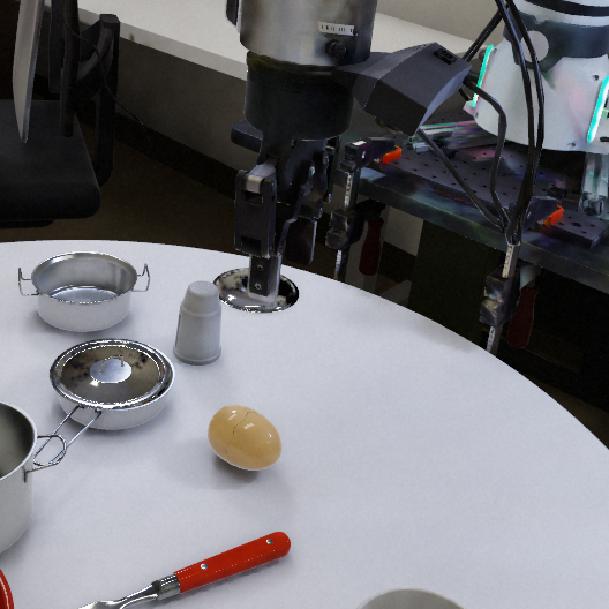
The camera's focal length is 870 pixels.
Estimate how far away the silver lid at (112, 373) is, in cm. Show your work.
Physical size ≈ 9.8 cm
Edges: (49, 373), (170, 373)
Size in the image = 170 − 49 = 121 px
Depth = focal length × physical size ÷ size in the image = 870 × 9.8 ÷ 121 = 70.5 cm
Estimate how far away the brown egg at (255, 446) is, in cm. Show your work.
Physical size ≈ 4.1 cm
Edges: (246, 469), (267, 417)
Size in the image = √((267 − 246)² + (469 − 417)²) = 56 px
Depth = focal length × physical size ÷ size in the image = 870 × 4.1 ÷ 56 = 63.7 cm
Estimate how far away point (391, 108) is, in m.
0.51
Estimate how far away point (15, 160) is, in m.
1.73
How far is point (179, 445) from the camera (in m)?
0.70
